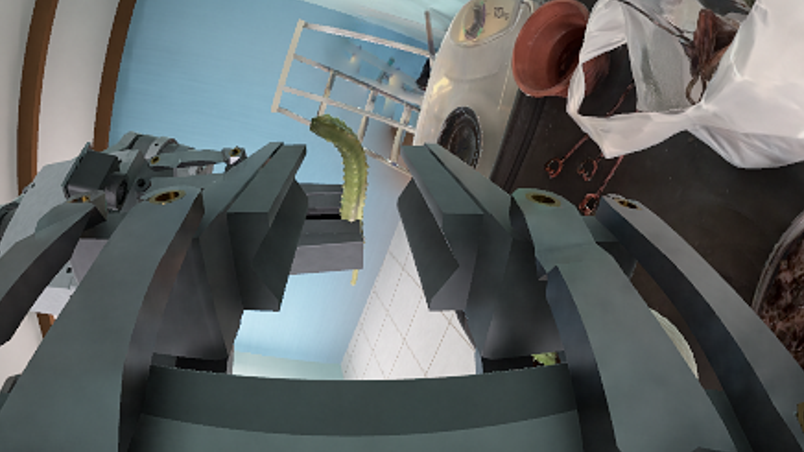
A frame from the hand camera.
Q1. How much do I need to move up or down, in my own frame, to center the gripper on the spot at (651, 126)? In cm, please. Leave out the unit. Count up as positive.
A1. 2.2

Q2. Report the distance the spot at (651, 126) lies ahead of the fingertips along the gripper's heading. In cm, please. Leave out the unit.
A2. 8.1

Q3. If I wanted my jaws lined up with the spot at (745, 262), how far would I slide sideways? In cm, please. Leave out the unit. Positive means right.
A3. 29.2

